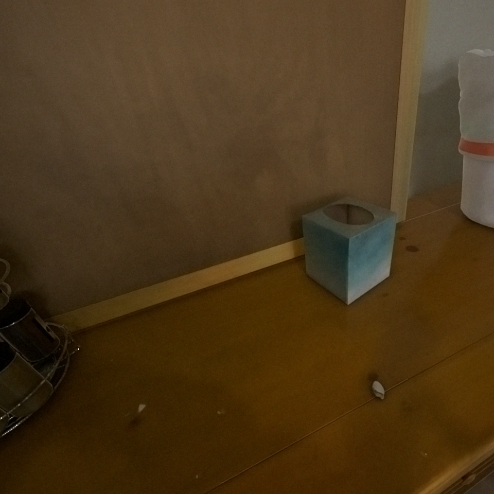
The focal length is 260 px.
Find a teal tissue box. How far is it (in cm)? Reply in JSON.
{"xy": [349, 264], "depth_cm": 38.9}
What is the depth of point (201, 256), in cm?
47.5
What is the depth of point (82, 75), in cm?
31.8
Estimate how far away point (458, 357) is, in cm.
33.6
